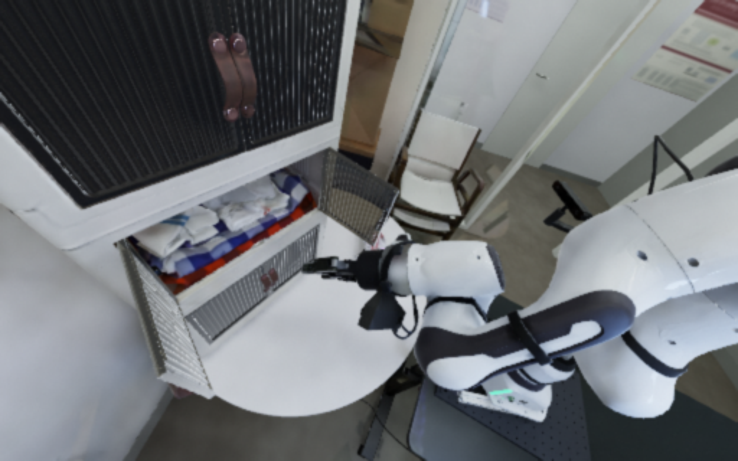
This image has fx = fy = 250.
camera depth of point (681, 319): 36 cm
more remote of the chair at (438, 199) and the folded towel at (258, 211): the chair
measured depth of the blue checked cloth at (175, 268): 49 cm
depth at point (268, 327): 77 cm
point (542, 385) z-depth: 59 cm
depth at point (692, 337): 36 cm
